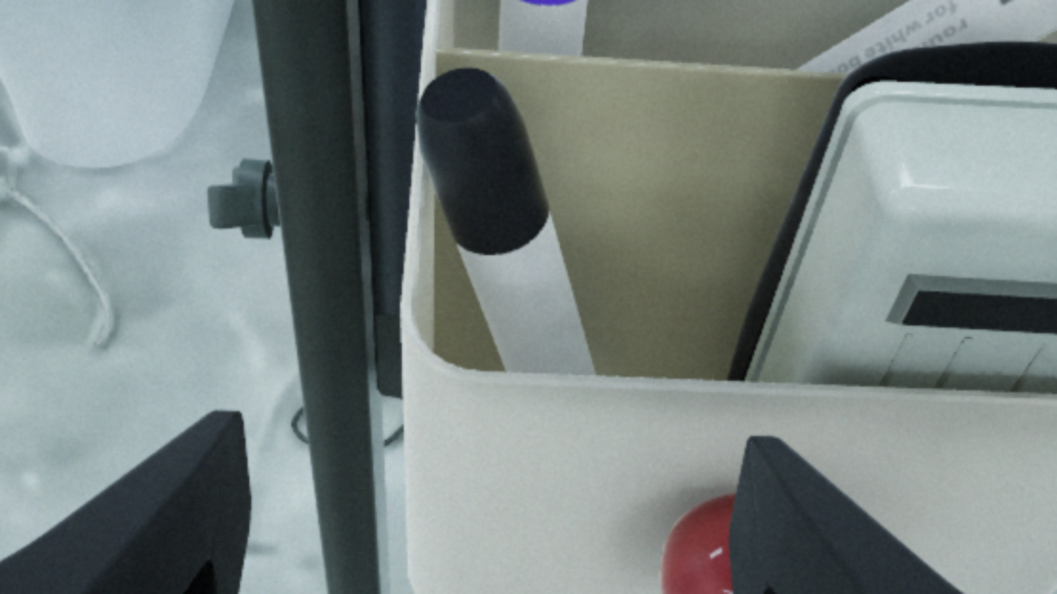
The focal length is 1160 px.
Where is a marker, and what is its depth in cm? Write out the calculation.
Position in the image: (520, 305)
Endpoints: (457, 242), (550, 214)
Span in pixels = sqrt((550 - 457)^2 + (242 - 214)^2) = 97 px
Actual span: about 1.6 cm
Distance from the camera = focal length * actual span / span in pixels = 1160 * 1.6 / 97 = 19.1 cm
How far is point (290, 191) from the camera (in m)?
0.269
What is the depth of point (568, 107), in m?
0.195
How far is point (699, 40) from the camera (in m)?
0.246
